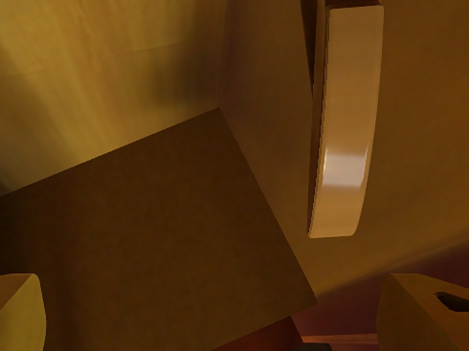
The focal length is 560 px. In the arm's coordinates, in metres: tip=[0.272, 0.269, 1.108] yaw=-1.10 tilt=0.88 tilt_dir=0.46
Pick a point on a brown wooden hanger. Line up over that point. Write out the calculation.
Brown wooden hanger: at (345, 13)
Where the gripper would land: (198, 336)
Offset right in the image ≈ 0.035 m
Offset up in the image ≈ 0.069 m
Image right, in the arm's axes = (cos(yaw), sin(yaw)) = (cos(-1.10), sin(-1.10)) = (0.454, -0.891)
Image up, in the arm's axes = (-sin(yaw), cos(yaw)) = (0.891, 0.454)
Move = offset right × image right + offset up × image up = 0.035 × (0.454, -0.891) + 0.069 × (0.891, 0.454) = (0.077, 0.000) m
New position = tip + move = (0.272, 0.269) + (0.077, 0.000) = (0.349, 0.269) m
Distance to move = √(0.077² + 0.000²) = 0.077 m
Lined up to begin with (within 0.02 m)? 0.077 ≥ 0.02, so no
